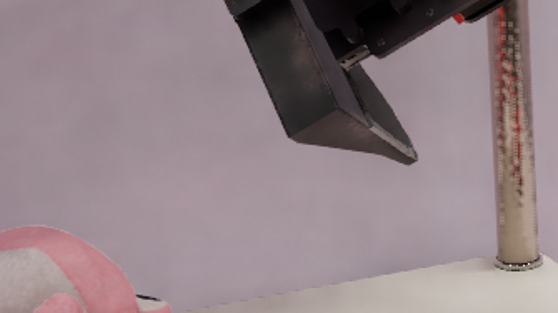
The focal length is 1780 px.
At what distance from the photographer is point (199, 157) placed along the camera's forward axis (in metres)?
1.071

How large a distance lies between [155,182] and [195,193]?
2.5 cm

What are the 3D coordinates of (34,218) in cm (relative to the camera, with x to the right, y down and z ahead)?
(-14.5, 3.7, 106.5)

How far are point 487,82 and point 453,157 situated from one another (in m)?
0.051

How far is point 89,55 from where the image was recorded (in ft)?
3.428

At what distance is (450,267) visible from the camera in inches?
41.22

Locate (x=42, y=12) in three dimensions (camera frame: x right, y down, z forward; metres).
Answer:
(-0.136, -0.083, 1.034)

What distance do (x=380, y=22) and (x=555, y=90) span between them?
1.629 feet

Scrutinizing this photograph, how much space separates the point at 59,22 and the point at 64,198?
0.106 m

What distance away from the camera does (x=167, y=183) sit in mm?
1072

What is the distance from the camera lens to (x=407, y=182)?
1.095 m

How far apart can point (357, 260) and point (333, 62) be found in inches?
17.74

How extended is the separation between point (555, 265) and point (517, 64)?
0.409 ft

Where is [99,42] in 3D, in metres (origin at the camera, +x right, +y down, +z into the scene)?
(-0.104, -0.066, 1.044)

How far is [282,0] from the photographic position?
2.156 feet

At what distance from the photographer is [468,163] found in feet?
3.603

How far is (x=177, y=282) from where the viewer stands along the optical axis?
3.573ft

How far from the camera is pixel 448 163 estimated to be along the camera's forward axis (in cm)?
109.6
